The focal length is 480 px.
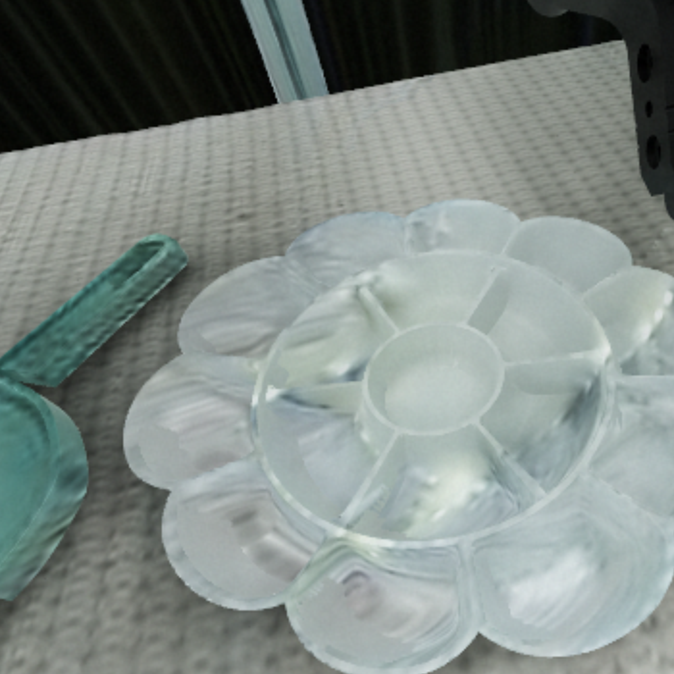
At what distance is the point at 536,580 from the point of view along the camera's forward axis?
0.101m

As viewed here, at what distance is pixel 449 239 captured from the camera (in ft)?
0.617

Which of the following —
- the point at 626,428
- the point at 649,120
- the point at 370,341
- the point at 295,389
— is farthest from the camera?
the point at 370,341

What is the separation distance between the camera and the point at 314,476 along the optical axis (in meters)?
0.142

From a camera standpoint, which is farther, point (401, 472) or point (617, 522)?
point (401, 472)

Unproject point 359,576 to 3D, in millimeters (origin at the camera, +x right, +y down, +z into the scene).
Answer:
(6, 62, 118)

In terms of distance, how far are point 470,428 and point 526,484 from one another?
2.3cm

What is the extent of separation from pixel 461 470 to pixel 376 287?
7.6 cm

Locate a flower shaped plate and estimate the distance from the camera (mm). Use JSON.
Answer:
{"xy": [420, 347], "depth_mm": 156}

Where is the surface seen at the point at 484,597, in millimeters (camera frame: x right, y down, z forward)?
(31, 57, 92)

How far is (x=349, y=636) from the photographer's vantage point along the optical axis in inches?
4.01

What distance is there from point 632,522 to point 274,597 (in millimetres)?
83

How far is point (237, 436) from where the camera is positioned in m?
0.163

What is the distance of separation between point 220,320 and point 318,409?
53mm

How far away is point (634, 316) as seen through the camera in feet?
0.455

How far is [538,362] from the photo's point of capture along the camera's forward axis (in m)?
0.129

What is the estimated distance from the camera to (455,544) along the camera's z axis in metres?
0.101

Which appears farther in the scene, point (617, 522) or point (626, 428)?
point (626, 428)
